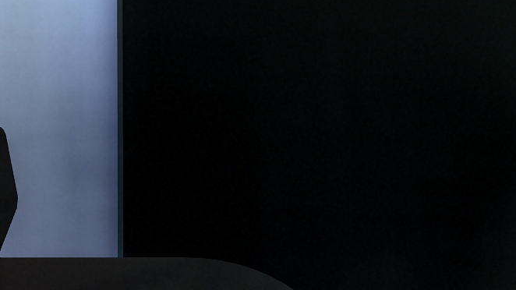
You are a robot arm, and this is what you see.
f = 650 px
How far is it from the fingertips to the spot at pixel (402, 191) (inches)? Digits only.
Answer:
1.1
Relative to my fingertips, how far to the side is the spot at pixel (225, 178) (inches)? Digits only. Positive means left.
Answer:
0.5
How far is the spot at pixel (225, 178) beyond where the jaws currently end, along the gripper axis (inches)? Digits only.
Answer:
0.7
